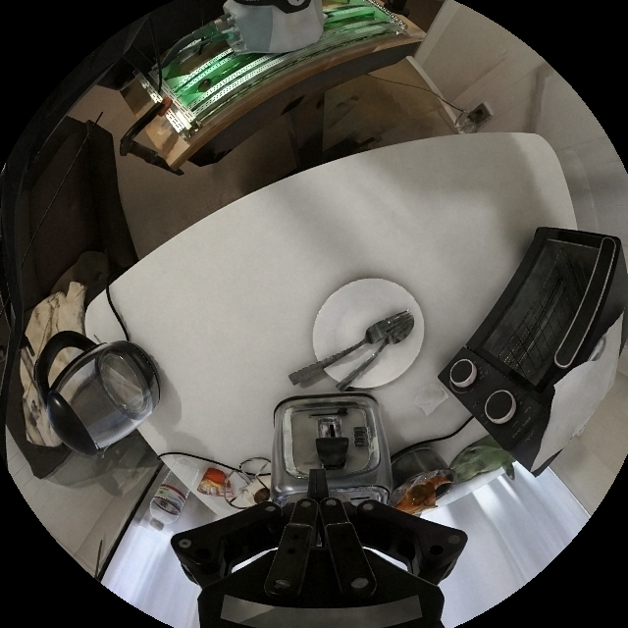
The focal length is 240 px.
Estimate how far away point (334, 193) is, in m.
0.308
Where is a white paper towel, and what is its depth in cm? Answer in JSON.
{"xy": [569, 392], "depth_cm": 14.0}
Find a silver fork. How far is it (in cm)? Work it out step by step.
Position in the image: (375, 332)
Edge pixels: (292, 383), (410, 312)
Apparent span = √((410 − 292)² + (383 − 312)²) = 138 px
Real span ≈ 20.7 cm
Depth = focal length × real span ÷ apparent span = 240 × 20.7 ÷ 138 = 36.0 cm
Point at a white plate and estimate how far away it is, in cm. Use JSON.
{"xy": [333, 334], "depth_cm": 34.9}
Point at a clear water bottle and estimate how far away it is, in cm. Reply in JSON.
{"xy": [173, 500], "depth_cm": 30.7}
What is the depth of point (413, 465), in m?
0.364
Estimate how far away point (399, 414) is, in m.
0.393
